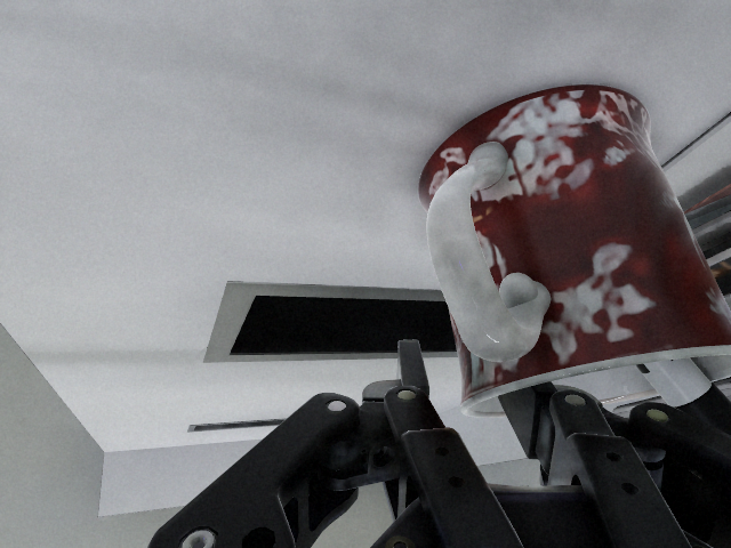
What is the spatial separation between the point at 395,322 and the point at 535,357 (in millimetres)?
330

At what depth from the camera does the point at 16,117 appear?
0.462 ft

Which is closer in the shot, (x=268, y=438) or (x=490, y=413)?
(x=268, y=438)

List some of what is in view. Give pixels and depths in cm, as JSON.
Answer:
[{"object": "red mug", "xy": [576, 219], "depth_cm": 13.9}]

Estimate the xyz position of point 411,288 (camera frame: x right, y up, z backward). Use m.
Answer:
(0.030, -0.009, -0.304)

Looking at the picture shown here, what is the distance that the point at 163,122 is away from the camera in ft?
0.49

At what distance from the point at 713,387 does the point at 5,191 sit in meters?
0.26

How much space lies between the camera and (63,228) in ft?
0.64

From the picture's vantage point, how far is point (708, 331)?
123 mm

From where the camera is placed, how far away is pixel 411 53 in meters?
0.14

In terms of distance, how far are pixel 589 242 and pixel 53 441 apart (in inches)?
38.04

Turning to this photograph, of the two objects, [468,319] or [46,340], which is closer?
[468,319]

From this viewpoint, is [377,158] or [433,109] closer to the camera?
[433,109]

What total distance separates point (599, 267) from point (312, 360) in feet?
1.08

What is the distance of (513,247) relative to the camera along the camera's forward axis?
0.14 metres

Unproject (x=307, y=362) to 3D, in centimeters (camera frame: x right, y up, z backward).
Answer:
(-5.4, -8.2, -44.0)

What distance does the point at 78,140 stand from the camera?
152 millimetres

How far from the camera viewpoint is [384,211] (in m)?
0.21
